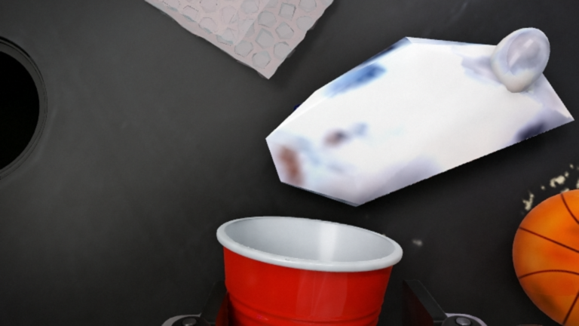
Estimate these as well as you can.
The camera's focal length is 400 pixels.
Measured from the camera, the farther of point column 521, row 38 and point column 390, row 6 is point column 390, row 6.
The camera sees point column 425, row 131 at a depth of 182mm.
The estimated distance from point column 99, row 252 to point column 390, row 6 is 203mm.
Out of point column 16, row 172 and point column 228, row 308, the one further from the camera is point column 16, row 172.
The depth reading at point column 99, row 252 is 204mm.
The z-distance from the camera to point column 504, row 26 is 218mm.
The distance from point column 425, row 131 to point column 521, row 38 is 58mm.
